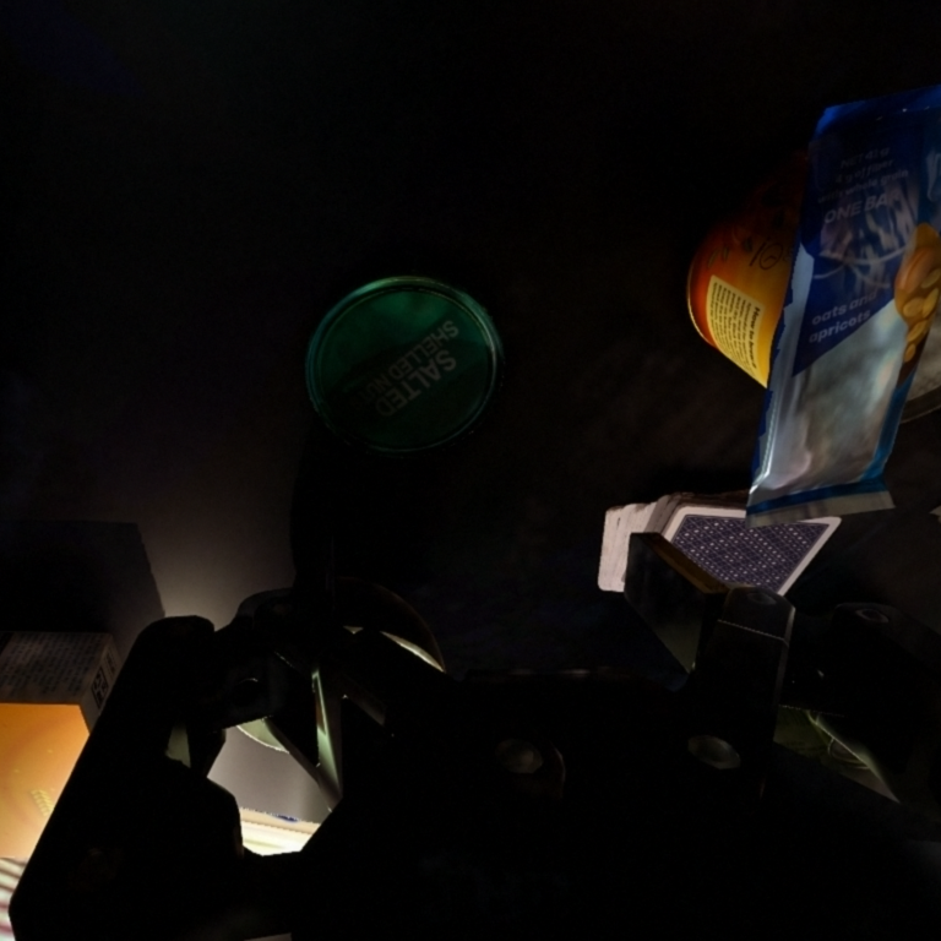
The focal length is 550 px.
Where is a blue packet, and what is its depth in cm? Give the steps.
Position in the image: (860, 304)
Edge pixels: (798, 520), (916, 89)
Apparent size = sqrt((916 - 798)**2 + (520 - 89)**2) = 447 px
Physical size ~ 13.2 cm
Depth = focal length * physical size / apparent size = 550 * 13.2 / 447 = 16.2 cm
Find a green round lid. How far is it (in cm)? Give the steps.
Position in the image: (407, 393)
Edge pixels: (305, 363), (503, 363)
Apparent size = 503 - 305 = 198 px
Physical size ~ 8.6 cm
Depth = focal length * physical size / apparent size = 550 * 8.6 / 198 = 23.9 cm
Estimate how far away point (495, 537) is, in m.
0.308
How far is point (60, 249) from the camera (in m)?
0.212
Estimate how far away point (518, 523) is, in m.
0.303
